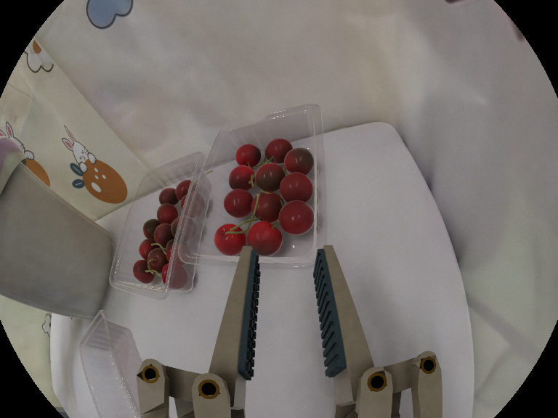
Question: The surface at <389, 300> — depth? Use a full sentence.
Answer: The range from the camera to the surface at <389, 300> is 13.3 centimeters.

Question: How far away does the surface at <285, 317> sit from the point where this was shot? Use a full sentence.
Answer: The distance from the camera to the surface at <285, 317> is 15.5 centimeters.

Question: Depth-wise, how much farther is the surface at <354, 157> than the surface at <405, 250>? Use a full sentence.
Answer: From the camera, the surface at <354, 157> is more distant than the surface at <405, 250> by 6.2 centimeters.

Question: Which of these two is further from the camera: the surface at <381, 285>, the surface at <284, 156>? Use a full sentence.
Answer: Measured from the camera, the farther of the surface at <381, 285> and the surface at <284, 156> is the surface at <284, 156>.

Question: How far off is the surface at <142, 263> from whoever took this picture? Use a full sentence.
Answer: The camera sees the surface at <142, 263> at a depth of 20.6 centimeters.

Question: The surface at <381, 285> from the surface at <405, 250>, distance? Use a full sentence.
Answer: The distance from the surface at <381, 285> to the surface at <405, 250> is 3.6 centimeters.

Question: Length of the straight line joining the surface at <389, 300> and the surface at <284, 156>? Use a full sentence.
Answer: The vector from the surface at <389, 300> to the surface at <284, 156> has a length of 17.2 centimeters.

